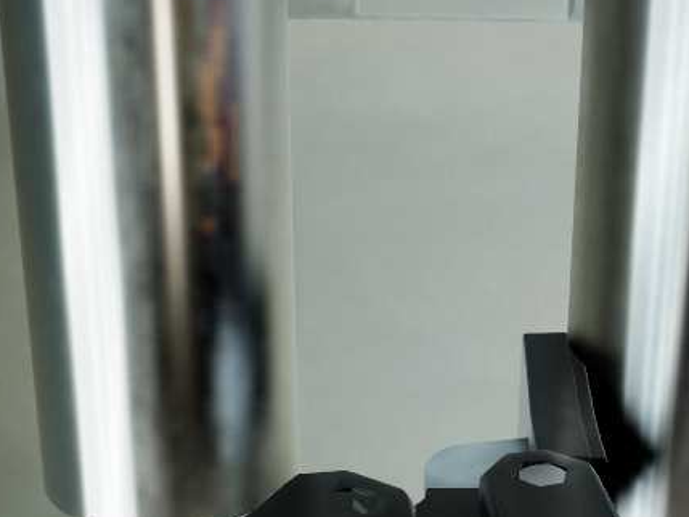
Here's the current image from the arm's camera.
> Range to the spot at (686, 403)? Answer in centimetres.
14.3 centimetres
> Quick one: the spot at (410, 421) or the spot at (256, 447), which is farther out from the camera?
The spot at (410, 421)
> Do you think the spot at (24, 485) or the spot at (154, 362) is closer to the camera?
The spot at (154, 362)
